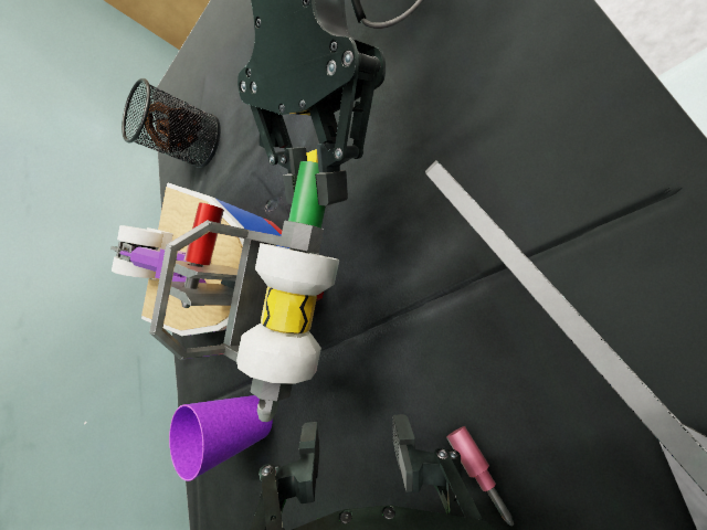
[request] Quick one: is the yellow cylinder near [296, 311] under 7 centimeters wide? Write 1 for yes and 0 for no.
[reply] 1
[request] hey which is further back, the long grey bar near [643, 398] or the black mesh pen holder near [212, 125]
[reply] black mesh pen holder
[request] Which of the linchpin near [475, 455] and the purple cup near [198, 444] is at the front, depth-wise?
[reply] linchpin
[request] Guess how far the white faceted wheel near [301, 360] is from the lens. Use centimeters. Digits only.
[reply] 17.5
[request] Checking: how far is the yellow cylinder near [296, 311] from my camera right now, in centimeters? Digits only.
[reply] 18.0
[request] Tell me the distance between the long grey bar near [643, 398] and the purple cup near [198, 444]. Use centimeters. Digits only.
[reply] 35.4
